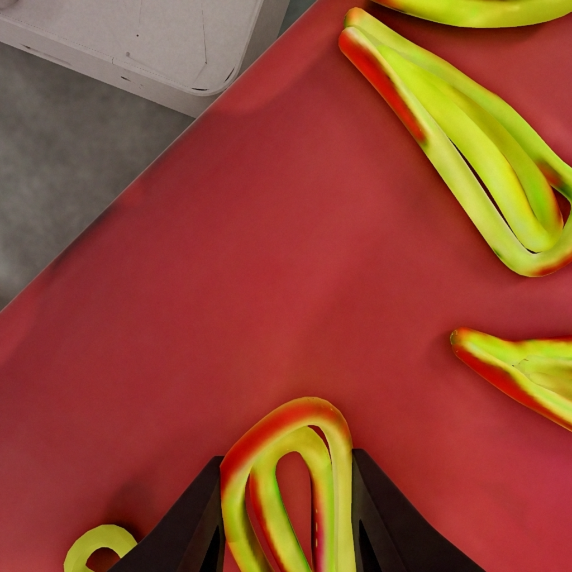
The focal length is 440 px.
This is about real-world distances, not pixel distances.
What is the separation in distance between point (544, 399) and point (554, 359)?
0.011 meters

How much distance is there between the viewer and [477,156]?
99 millimetres

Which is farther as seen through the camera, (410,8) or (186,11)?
(186,11)

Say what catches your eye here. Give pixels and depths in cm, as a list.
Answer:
- yellow loop petal (262,446): 9.4 cm

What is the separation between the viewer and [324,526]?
0.335 ft

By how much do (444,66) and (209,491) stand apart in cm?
10.5

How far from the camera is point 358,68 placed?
102mm

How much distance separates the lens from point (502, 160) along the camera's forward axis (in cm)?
9.8

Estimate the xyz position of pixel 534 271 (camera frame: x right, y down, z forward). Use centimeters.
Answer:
(6.1, -0.4, 10.8)

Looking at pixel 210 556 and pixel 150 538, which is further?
pixel 210 556

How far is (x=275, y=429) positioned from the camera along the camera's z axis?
0.094 m

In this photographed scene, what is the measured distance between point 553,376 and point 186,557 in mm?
95

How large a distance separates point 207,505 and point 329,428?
0.101 ft

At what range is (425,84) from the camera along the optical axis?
0.099 meters

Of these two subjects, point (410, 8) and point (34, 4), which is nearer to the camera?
point (410, 8)

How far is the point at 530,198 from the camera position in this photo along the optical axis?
10.6cm

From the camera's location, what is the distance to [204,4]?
54.1cm

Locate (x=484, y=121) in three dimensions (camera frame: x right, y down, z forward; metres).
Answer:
(0.045, -0.037, 0.099)
